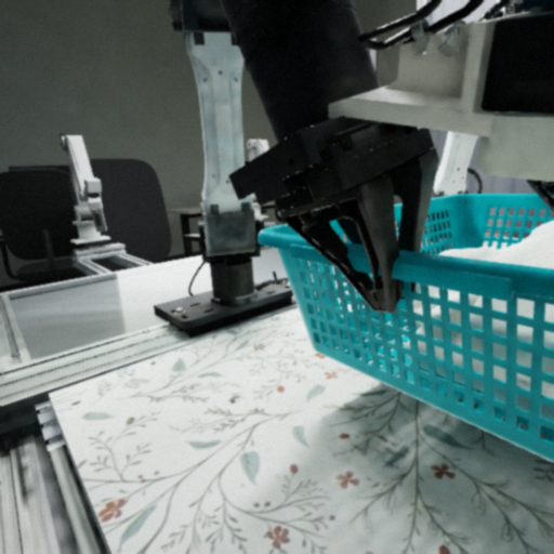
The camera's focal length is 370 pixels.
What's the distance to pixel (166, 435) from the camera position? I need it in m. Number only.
0.293

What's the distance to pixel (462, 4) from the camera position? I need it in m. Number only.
1.047

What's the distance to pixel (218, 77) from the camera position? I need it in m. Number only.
0.407

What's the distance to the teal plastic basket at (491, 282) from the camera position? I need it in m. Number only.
0.151

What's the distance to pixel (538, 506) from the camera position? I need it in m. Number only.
0.213

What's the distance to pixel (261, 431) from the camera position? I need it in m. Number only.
0.292

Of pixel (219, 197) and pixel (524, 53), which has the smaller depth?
pixel (524, 53)

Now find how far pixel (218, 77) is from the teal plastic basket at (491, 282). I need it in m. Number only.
0.371

